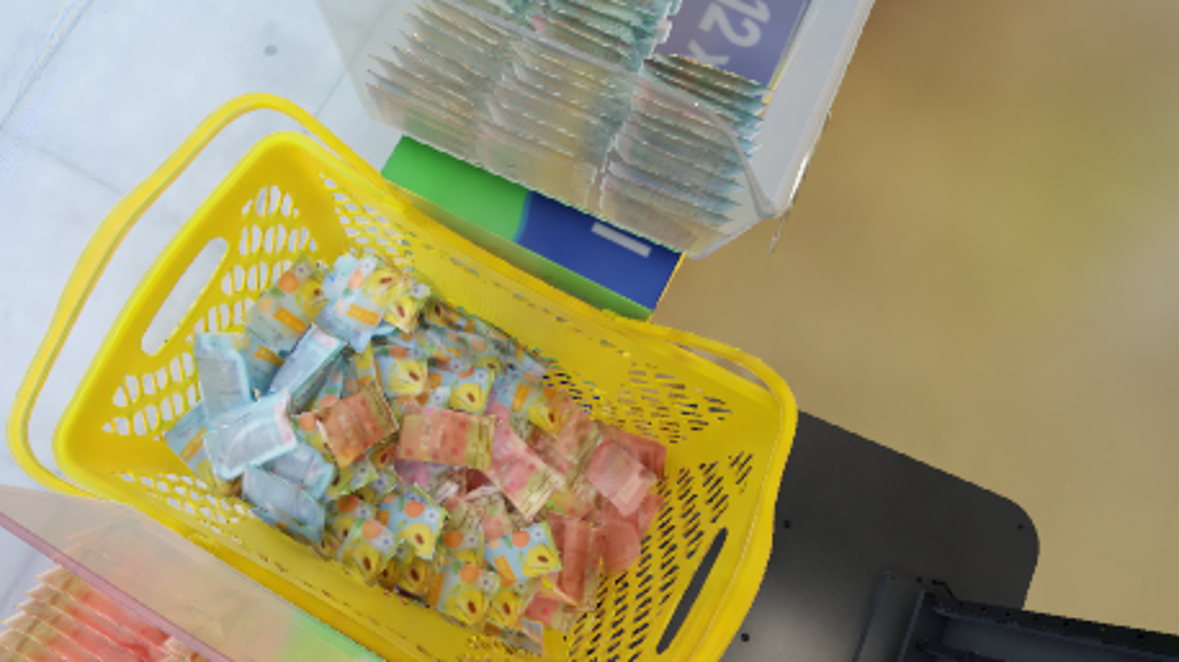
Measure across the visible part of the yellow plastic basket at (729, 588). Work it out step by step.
Real span ≈ 49.3 cm
Edges: (82, 248), (750, 607)
Span in the image = sqrt((750 - 82)^2 + (607 - 248)^2) = 758 px
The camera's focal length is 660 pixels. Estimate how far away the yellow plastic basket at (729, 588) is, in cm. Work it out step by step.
Distance = focal length * real span / span in the image = 660 * 49.3 / 758 = 42.9 cm
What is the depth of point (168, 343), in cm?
51.9
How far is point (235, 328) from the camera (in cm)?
57.6
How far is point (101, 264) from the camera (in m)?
0.424
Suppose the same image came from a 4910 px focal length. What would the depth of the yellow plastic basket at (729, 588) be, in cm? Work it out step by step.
Distance = focal length * real span / span in the image = 4910 * 49.3 / 758 = 319.3 cm
